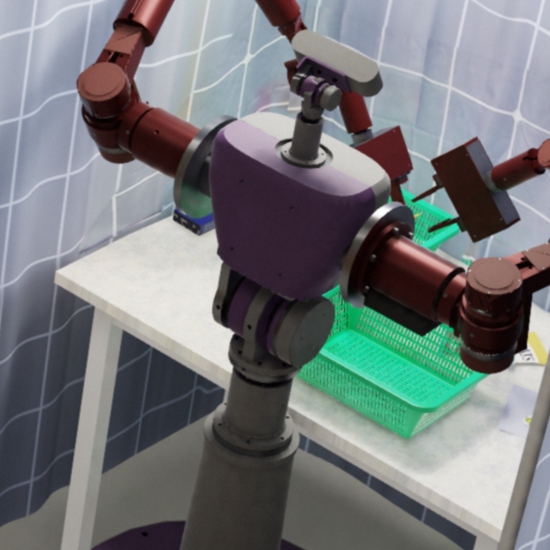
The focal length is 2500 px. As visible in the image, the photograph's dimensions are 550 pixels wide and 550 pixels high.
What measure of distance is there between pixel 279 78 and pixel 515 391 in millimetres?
817

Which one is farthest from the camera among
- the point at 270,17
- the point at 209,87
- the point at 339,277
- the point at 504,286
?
the point at 209,87

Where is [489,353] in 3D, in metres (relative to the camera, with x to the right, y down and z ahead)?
(0.322, 0.118, 3.755)

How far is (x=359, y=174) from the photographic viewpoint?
12.609ft

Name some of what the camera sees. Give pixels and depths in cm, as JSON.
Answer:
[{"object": "lavender sheet", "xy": [522, 396], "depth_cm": 434.9}]

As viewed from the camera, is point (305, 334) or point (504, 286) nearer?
point (504, 286)

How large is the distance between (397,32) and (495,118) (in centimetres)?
24.6

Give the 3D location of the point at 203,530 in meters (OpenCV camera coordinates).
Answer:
(-0.120, 0.429, 4.202)

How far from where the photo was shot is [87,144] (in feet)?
14.457

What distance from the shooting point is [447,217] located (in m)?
4.630

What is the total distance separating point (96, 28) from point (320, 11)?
573mm

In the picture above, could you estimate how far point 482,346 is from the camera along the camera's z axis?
12.273ft

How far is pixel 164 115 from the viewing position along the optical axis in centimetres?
402.6

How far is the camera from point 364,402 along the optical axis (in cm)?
421.5

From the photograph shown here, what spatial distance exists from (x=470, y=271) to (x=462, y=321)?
0.271 ft

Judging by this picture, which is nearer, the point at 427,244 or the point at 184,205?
the point at 184,205

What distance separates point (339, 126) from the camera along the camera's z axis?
475.9 centimetres

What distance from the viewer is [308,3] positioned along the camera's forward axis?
465.3 centimetres
